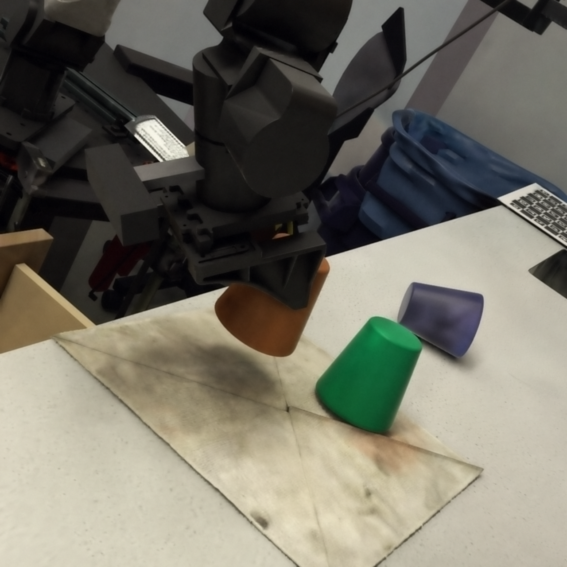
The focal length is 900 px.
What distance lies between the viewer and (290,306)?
708mm

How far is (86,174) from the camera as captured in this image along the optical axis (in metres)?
1.014

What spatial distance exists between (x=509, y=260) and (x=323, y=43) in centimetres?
99.5

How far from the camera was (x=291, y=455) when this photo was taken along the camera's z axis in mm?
700

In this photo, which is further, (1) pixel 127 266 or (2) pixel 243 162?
(1) pixel 127 266

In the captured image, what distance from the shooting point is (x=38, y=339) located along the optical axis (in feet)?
2.824

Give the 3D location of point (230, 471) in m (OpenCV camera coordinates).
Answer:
(-0.038, 0.135, 0.644)

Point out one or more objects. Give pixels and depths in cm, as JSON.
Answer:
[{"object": "green cup", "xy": [379, 348], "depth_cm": 76.2}, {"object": "purple-blue cup", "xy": [454, 323], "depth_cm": 99.8}]

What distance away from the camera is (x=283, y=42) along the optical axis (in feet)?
2.013

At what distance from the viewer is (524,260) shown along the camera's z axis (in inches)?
61.38

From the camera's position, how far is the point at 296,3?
1.832ft

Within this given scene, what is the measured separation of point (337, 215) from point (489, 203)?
409 millimetres

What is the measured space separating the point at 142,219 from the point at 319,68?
6.18 inches

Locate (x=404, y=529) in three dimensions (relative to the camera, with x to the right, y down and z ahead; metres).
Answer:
(0.093, 0.189, 0.691)

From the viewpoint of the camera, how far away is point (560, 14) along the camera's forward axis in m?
1.302

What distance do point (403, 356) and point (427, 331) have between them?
0.254 m

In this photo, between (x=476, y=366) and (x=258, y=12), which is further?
(x=476, y=366)

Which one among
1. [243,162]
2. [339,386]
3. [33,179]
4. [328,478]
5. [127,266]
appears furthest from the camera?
[127,266]
